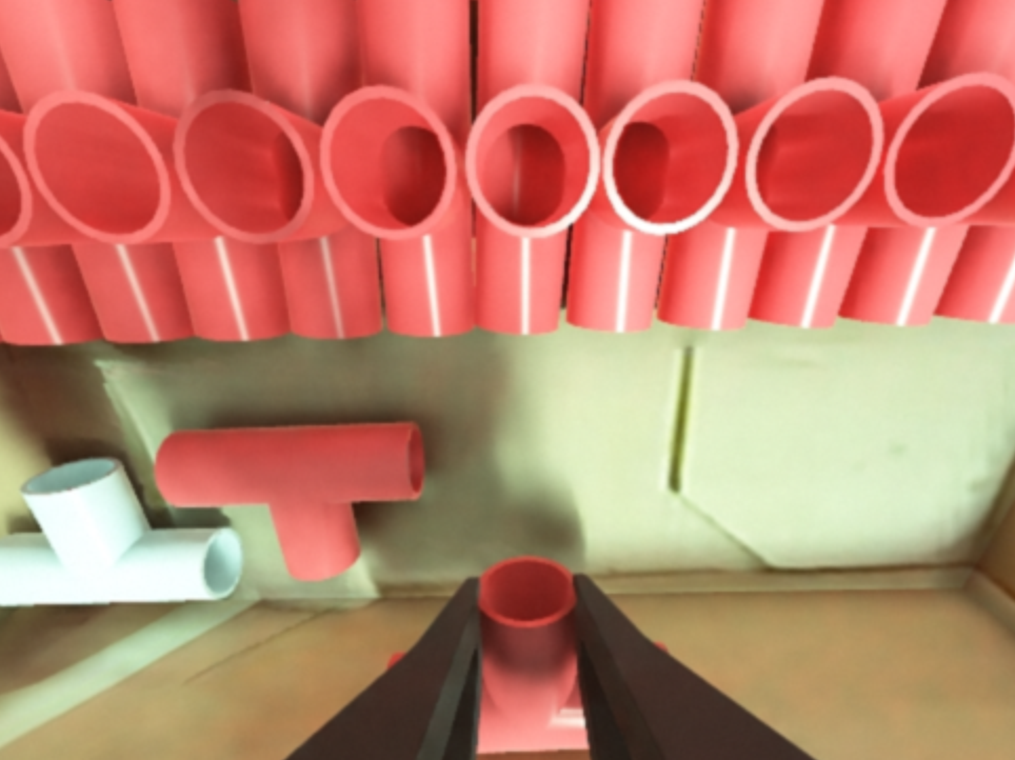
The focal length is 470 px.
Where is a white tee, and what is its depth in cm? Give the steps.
Location: (97, 563)
Edges: (106, 457), (110, 601)
Span in the image = √((110 − 106)² + (601 − 457)²) = 144 px
True span ≈ 4.7 cm
Depth = focal length × true span ÷ span in the image = 470 × 4.7 ÷ 144 = 15.3 cm
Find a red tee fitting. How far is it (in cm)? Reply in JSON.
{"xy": [283, 460], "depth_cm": 13.4}
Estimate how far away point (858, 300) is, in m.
0.122
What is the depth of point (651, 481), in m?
0.164
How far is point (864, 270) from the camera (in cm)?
11.9
